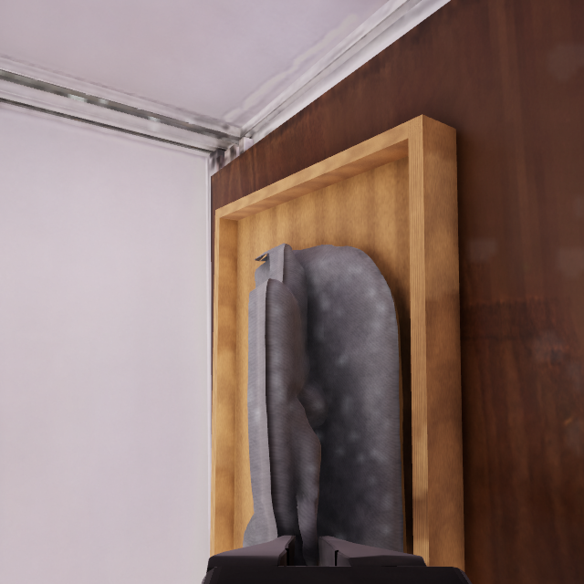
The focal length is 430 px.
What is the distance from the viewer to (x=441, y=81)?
0.214 m

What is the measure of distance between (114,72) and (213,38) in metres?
0.102

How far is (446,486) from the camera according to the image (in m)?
0.189

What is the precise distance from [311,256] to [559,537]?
0.555 ft

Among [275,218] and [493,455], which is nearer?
[493,455]

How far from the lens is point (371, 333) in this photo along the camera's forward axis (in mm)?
212

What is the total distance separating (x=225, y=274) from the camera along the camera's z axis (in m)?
0.356

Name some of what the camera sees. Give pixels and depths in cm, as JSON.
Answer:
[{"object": "wooden tray", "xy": [425, 157], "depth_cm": 19.2}]

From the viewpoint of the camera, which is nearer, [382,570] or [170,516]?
[382,570]

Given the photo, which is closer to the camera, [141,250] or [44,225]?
[44,225]

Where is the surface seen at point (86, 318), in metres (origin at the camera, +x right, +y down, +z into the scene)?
(-0.187, 0.024, 0.395)

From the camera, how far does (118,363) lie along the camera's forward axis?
1.335ft

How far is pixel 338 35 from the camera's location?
33.6 cm

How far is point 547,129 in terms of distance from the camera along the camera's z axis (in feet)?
0.566

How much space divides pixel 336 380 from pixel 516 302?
0.092m

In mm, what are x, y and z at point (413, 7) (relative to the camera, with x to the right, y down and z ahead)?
(79, -185, 282)

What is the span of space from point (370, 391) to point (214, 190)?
0.287 meters

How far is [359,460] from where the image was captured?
0.212 metres
